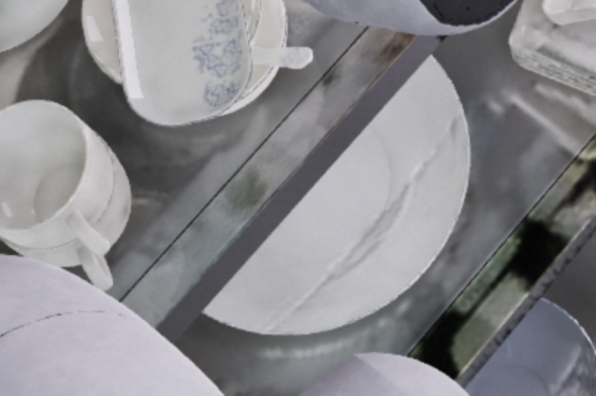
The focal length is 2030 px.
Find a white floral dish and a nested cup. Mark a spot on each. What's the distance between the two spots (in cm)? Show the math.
White floral dish: at (182, 35), depth ≈ 130.8 cm
Nested cup: at (66, 167), depth ≈ 133.2 cm
Gap across the image ≈ 11.8 cm
Depth gap = 133.2 - 130.8 = 2.4 cm
Distance = sqrt(gap across the image^2 + depth gap^2) = sqrt(11.8^2 + 2.4^2) = 12.0 cm
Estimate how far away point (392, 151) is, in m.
1.747
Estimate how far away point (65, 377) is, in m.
0.580
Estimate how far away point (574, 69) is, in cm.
169.3
